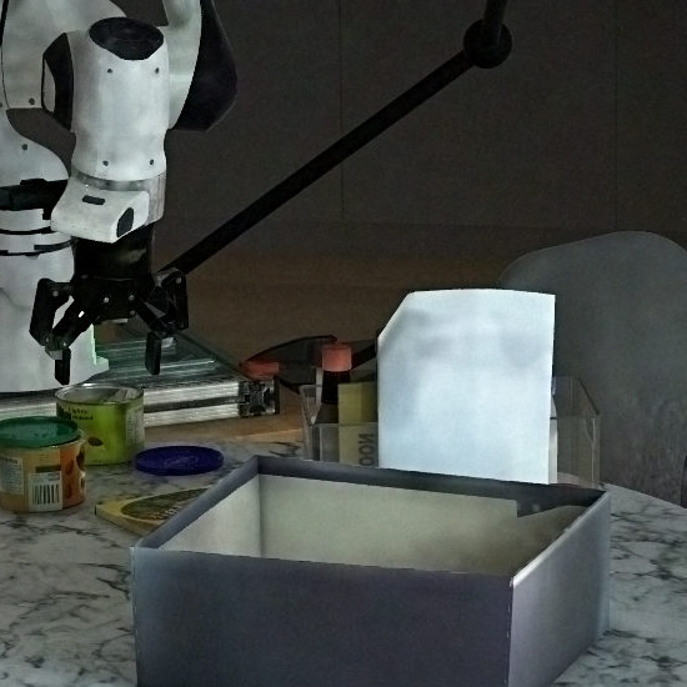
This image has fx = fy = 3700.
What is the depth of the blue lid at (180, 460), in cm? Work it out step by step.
Actual span ≈ 8.6 cm
Edges: (133, 460), (223, 460)
Apparent span = 223 - 133 = 90 px
Distance from the camera = focal length * actual span / apparent span = 3700 * 8.6 / 90 = 353.6 cm
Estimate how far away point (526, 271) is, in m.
4.039
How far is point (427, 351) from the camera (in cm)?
311.1
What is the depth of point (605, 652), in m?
2.917
